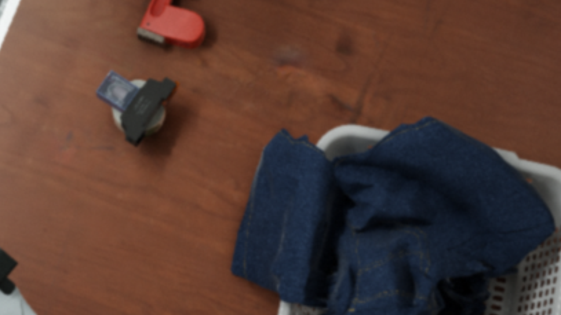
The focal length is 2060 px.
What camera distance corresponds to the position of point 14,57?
6.930 feet

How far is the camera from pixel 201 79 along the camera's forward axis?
211.7 centimetres

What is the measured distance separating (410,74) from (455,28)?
7.0 centimetres

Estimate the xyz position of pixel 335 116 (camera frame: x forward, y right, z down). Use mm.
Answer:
(2115, 57, -42)

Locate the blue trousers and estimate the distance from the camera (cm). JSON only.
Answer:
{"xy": [379, 270], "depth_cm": 192.3}

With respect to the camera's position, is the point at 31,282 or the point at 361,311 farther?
the point at 31,282

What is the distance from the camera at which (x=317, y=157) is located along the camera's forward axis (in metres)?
1.981

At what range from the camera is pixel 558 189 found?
201.0 centimetres

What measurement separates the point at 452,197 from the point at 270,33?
27.8cm

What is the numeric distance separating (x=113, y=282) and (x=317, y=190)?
24.1 cm

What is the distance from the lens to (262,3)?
2.140m

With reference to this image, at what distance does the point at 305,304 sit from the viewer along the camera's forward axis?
194.3cm

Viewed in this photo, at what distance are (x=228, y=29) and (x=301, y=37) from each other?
0.250 feet

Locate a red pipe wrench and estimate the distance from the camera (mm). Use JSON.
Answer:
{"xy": [171, 22], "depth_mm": 2107}

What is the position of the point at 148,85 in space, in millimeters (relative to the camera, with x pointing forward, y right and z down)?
(2059, -132, -72)

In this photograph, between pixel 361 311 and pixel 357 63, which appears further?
pixel 357 63

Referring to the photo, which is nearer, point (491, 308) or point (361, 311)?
point (361, 311)

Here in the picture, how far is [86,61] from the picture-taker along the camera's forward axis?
211.5cm

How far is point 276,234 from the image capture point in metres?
2.008
